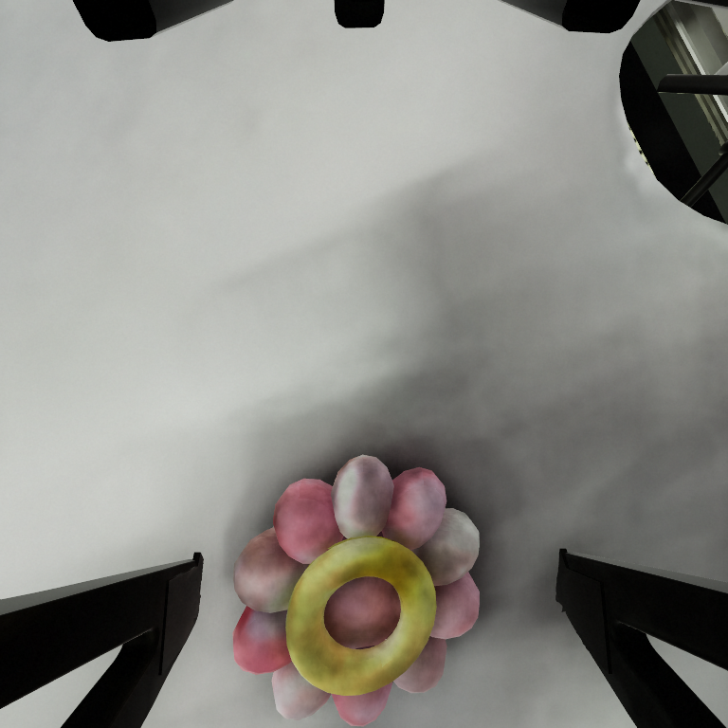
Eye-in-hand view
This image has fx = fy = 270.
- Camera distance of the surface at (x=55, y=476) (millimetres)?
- 81 millimeters
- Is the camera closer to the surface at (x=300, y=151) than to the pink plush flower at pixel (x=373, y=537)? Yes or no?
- no
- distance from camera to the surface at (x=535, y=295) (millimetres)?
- 87 millimeters
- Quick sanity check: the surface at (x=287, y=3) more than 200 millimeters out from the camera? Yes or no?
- no
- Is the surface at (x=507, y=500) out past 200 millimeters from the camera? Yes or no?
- no
